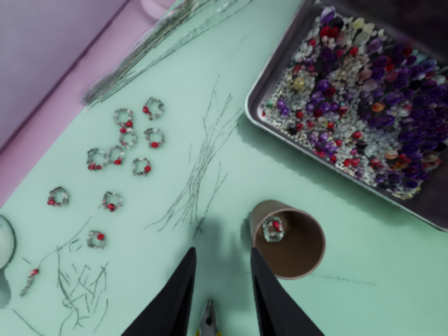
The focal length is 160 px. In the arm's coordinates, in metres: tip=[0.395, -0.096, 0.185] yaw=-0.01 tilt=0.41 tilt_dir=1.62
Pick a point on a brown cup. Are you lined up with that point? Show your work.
Brown cup: at (307, 255)
Where the gripper would land: (225, 209)
Gap right in the image ≈ 0.081 m
Gap up in the image ≈ -0.029 m
Image right, in the arm's axes = (cos(yaw), sin(yaw)) = (cos(-0.01), sin(-0.01)) = (1.000, -0.010)
Image up, in the arm's axes = (-sin(yaw), cos(yaw)) = (0.010, 1.000)
Move = gap right × image right + gap up × image up = 0.081 × (1.000, -0.010) + (-0.029) × (0.010, 1.000) = (0.081, -0.030) m
Goal = tip + move = (0.395, -0.096) + (0.081, -0.030) = (0.476, -0.126) m
Distance to move = √(0.081² + (-0.030)²) = 0.086 m
Lined up (within 0.02 m)? 0.086 ≥ 0.02, so no
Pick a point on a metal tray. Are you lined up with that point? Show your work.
Metal tray: at (409, 19)
Where the gripper would land: (225, 209)
Gap right in the image ≈ 0.204 m
Gap up in the image ≈ 0.221 m
Image right, in the arm's axes = (cos(yaw), sin(yaw)) = (cos(-0.01), sin(-0.01)) = (1.000, -0.010)
Image up, in the arm's axes = (-sin(yaw), cos(yaw)) = (0.010, 1.000)
Move = gap right × image right + gap up × image up = 0.204 × (1.000, -0.010) + 0.221 × (0.010, 1.000) = (0.206, 0.219) m
Goal = tip + move = (0.395, -0.096) + (0.206, 0.219) = (0.601, 0.123) m
Distance to move = √(0.206² + 0.219²) = 0.301 m
Lined up (within 0.02 m)? 0.301 ≥ 0.02, so no
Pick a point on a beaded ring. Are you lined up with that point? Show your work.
Beaded ring: at (104, 204)
Where the gripper would land: (225, 209)
Gap right in the image ≈ -0.160 m
Gap up in the image ≈ 0.007 m
Image right, in the arm's axes = (cos(yaw), sin(yaw)) = (cos(-0.01), sin(-0.01)) = (1.000, -0.010)
Image up, in the arm's axes = (-sin(yaw), cos(yaw)) = (0.010, 1.000)
Move = gap right × image right + gap up × image up = -0.160 × (1.000, -0.010) + 0.007 × (0.010, 1.000) = (-0.160, 0.009) m
Goal = tip + move = (0.395, -0.096) + (-0.160, 0.009) = (0.235, -0.087) m
Distance to move = √((-0.160)² + 0.009²) = 0.160 m
Lined up (within 0.02 m)? 0.160 ≥ 0.02, so no
